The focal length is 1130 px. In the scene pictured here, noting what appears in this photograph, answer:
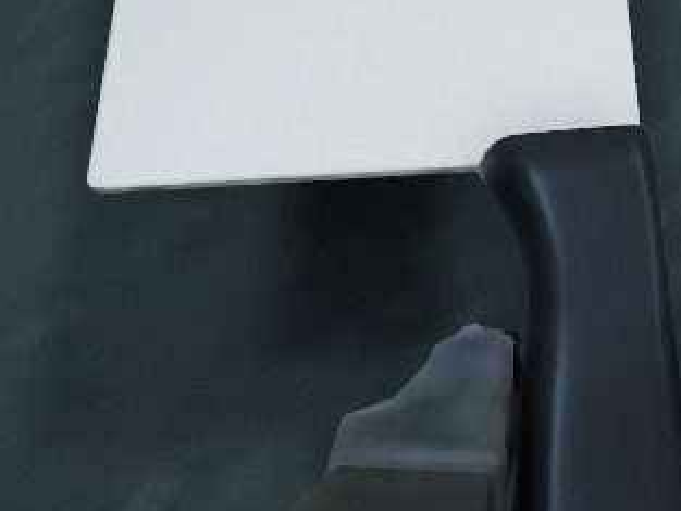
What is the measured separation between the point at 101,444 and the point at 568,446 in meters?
0.073

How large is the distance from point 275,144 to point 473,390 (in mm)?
32

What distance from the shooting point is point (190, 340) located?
145mm

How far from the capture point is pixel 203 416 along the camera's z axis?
14.3 cm

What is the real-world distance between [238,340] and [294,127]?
1.82 inches

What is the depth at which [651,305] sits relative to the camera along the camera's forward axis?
0.091 meters

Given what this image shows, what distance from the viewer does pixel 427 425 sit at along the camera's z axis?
0.265 feet

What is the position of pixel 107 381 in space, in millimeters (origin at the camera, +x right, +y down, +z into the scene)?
(-29, 16, 145)

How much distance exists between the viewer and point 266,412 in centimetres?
14.3

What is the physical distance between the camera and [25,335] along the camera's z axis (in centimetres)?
14.6

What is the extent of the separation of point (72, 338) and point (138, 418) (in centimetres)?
1.3

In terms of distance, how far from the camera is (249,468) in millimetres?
142

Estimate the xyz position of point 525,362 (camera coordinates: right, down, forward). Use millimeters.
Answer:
(16, 9, 95)

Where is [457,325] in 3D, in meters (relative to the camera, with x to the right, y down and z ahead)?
(0.015, 0.009, 0.143)

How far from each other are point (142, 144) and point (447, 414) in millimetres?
41

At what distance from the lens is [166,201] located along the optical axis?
148 millimetres

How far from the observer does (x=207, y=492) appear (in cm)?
14.2
